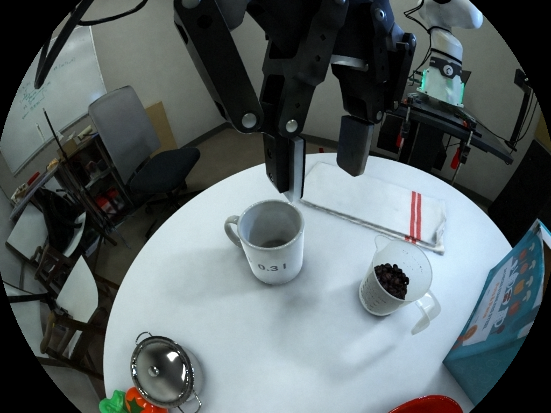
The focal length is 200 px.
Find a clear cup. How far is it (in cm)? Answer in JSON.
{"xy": [429, 305], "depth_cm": 14.9}
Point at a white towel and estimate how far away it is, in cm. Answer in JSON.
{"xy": [398, 206], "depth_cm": 34.5}
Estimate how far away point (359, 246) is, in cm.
30.5
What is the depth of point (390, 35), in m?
0.066
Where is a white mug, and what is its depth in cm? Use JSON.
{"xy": [278, 235], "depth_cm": 31.3}
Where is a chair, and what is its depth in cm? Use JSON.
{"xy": [76, 298], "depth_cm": 54.8}
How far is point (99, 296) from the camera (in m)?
0.920
